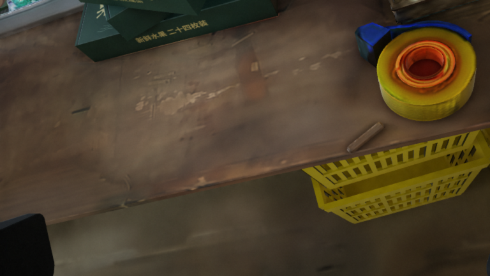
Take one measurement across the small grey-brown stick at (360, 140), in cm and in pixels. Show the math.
Actual span ≈ 6.6 cm
Edge pixels: (348, 151), (382, 123)
Span in the image = √((382 - 348)² + (151 - 123)²) = 44 px
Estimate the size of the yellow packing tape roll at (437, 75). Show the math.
Actual span ≈ 14.6 cm
Edge pixels: (415, 23), (418, 120)
Span in the image = √((418 - 415)² + (120 - 23)²) = 97 px
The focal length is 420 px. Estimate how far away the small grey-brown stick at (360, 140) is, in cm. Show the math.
Distance = focal length × actual span / span in the image = 420 × 6.6 / 44 = 63.0 cm
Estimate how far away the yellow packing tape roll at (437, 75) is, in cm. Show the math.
Distance = focal length × actual span / span in the image = 420 × 14.6 / 97 = 63.2 cm
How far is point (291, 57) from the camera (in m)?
0.765
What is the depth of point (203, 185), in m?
0.726
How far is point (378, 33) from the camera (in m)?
0.640
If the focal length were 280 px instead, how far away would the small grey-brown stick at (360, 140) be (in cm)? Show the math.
Distance = focal length × actual span / span in the image = 280 × 6.6 / 44 = 42.0 cm
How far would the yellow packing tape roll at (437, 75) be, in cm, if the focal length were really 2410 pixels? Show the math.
Distance = focal length × actual span / span in the image = 2410 × 14.6 / 97 = 362.7 cm
